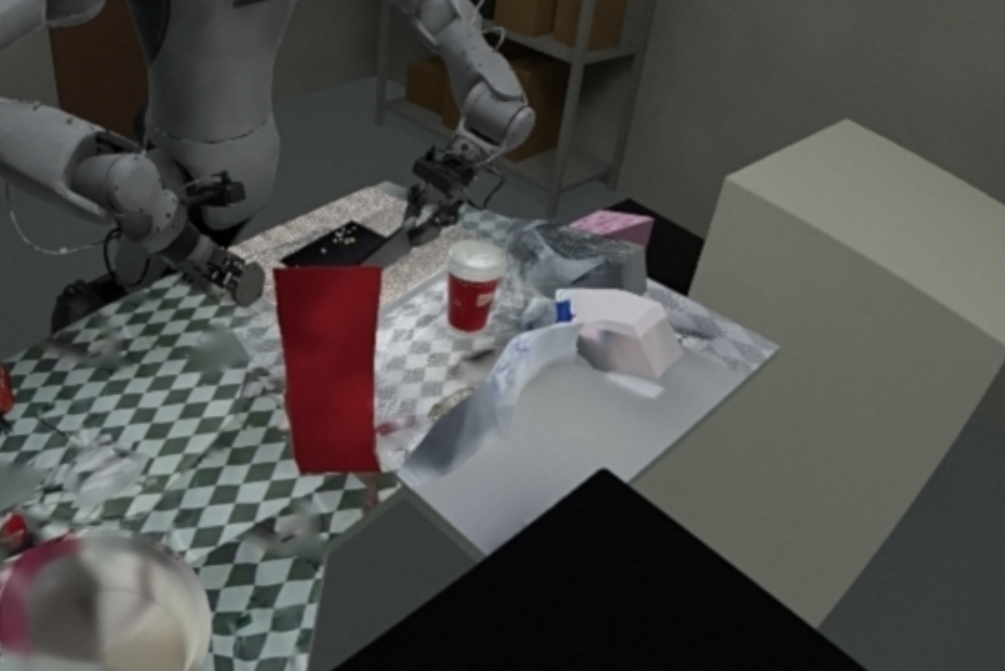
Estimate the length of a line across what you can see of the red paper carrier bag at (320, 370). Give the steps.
Physical span: about 10.2 cm
Opposite edges: (285, 371), (374, 369)
Apparent span = sqrt((374 - 285)^2 + (371 - 369)^2) = 89 px
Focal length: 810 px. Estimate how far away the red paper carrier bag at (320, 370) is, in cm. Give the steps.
Depth = focal length * physical span / apparent span = 810 * 10.2 / 89 = 92.8 cm
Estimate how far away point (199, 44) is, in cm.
111.8
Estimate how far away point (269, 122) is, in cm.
136.0
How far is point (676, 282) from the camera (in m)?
1.59
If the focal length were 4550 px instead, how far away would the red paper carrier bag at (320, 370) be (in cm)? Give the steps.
Depth = focal length * physical span / apparent span = 4550 * 10.2 / 89 = 521.5 cm
